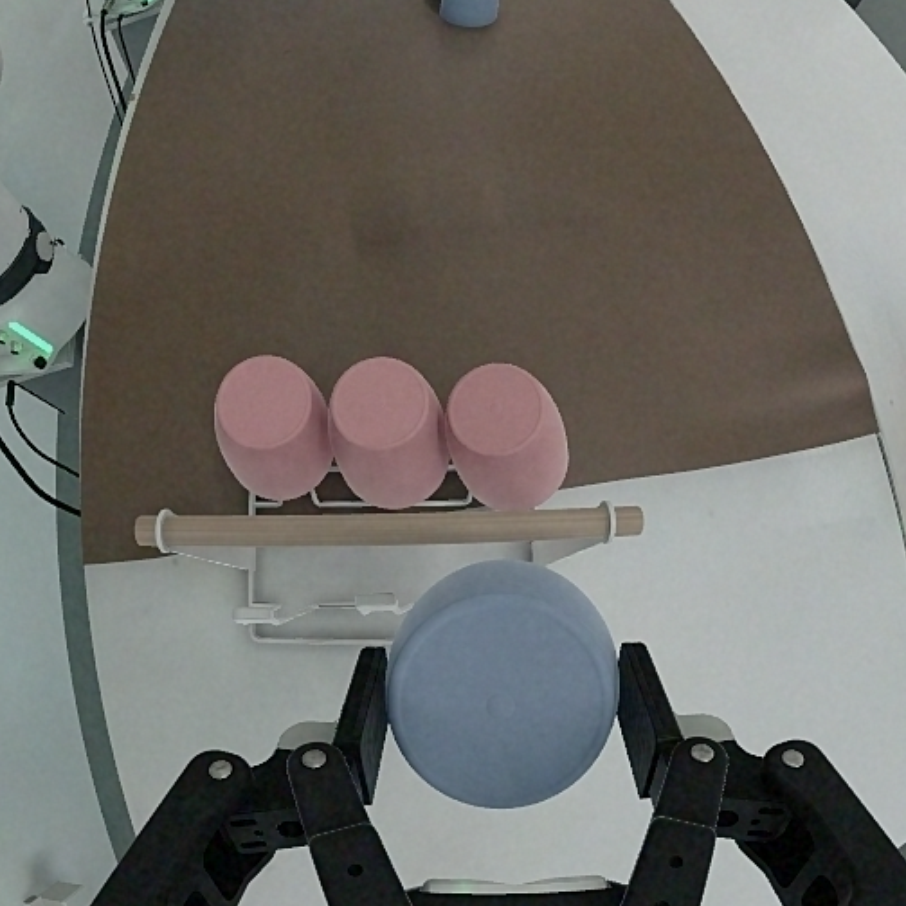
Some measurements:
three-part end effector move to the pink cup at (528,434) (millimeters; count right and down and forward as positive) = (18, -23, 155)
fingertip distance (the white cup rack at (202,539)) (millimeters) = 164
